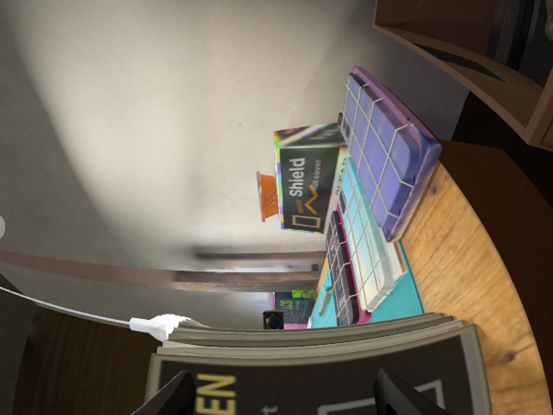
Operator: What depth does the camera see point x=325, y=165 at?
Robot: 32.4 cm
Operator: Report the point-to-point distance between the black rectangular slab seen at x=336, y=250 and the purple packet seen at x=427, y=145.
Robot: 22.7 cm
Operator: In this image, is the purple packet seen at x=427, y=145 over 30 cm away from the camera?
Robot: no
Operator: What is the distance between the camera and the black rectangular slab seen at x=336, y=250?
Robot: 34.0 cm
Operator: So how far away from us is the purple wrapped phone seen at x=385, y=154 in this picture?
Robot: 18.0 cm
